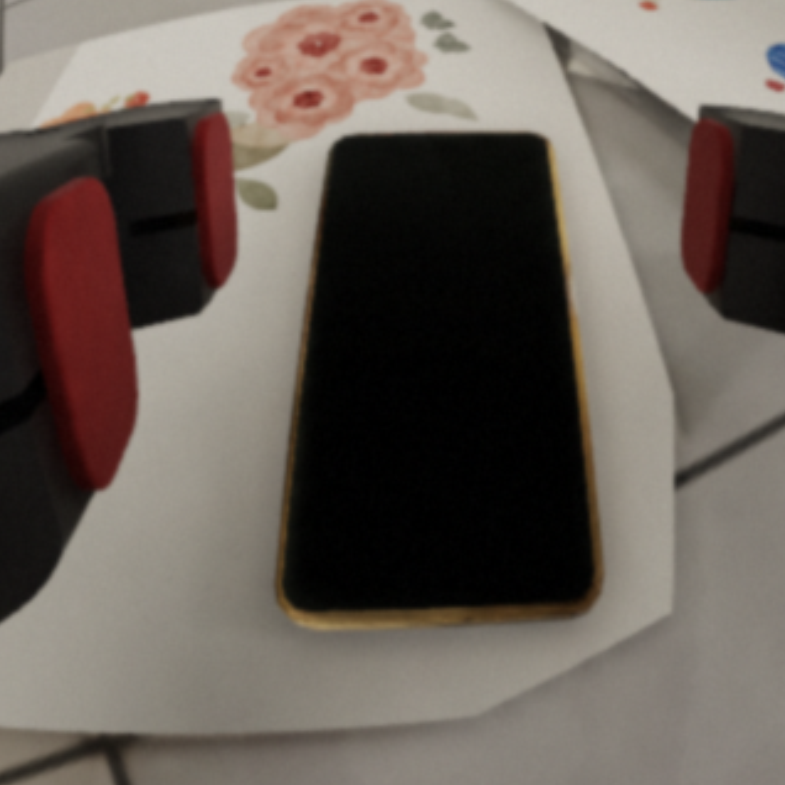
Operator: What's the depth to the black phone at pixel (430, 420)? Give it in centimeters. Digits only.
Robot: 19.0
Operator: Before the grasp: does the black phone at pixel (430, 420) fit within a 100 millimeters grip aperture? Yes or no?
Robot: Yes.
